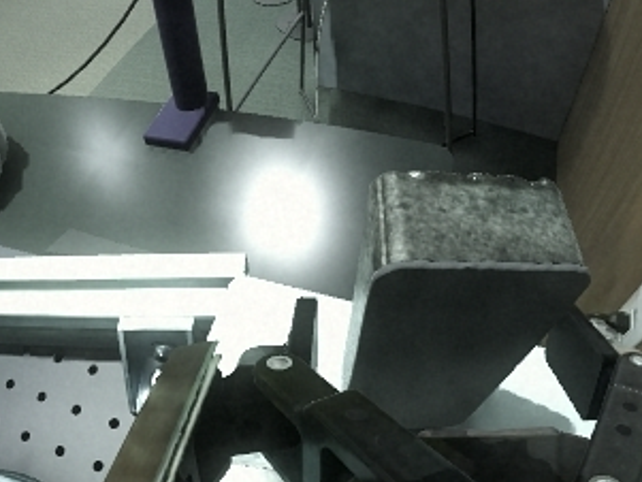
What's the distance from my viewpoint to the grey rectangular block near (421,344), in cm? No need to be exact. 14 centimeters
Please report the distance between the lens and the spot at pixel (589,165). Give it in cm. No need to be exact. 101 centimeters
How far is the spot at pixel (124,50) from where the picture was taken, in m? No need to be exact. 1.78 meters
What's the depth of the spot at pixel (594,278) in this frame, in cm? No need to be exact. 82 centimeters
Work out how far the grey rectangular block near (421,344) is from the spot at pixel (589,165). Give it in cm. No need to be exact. 105 centimeters
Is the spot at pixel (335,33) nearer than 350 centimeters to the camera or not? yes
